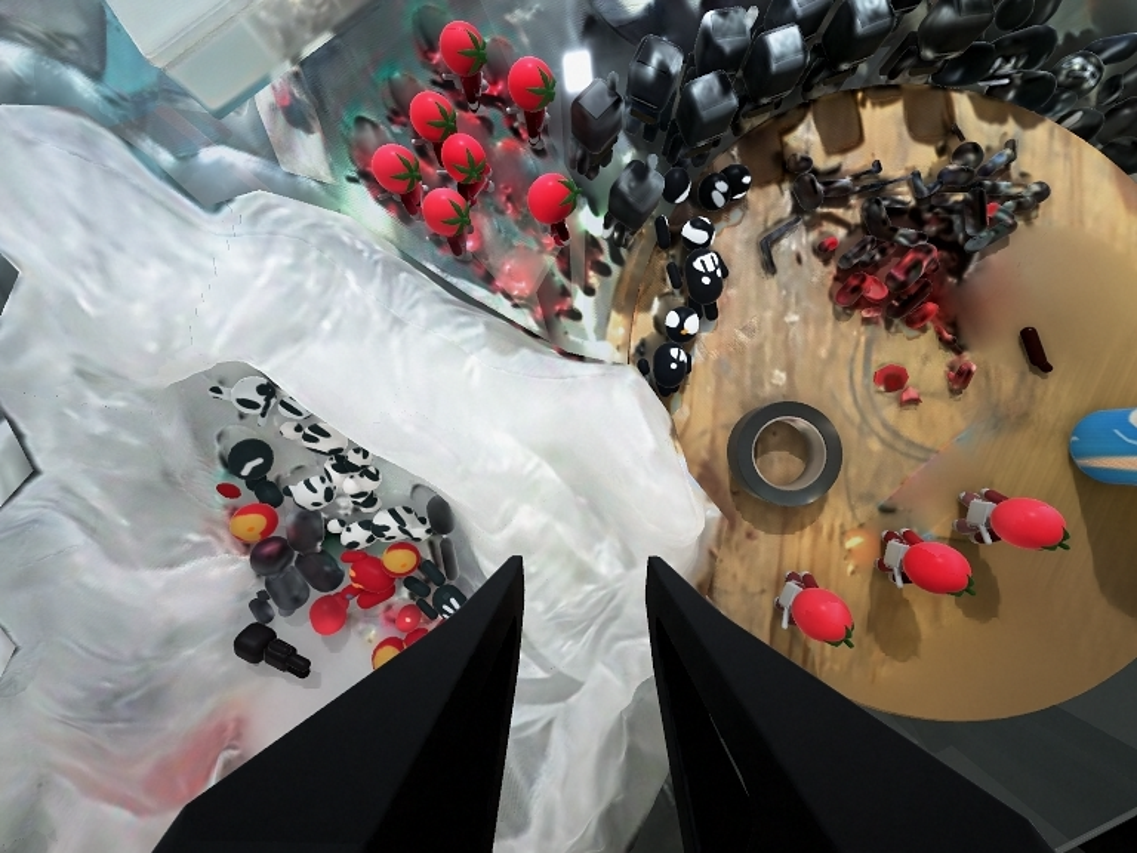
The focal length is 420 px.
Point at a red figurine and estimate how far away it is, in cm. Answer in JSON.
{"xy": [447, 208], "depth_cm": 24.0}
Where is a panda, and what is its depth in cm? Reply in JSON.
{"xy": [264, 394], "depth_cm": 27.0}
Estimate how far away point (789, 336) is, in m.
0.27
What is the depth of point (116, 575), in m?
0.24
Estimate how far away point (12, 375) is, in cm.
20.0
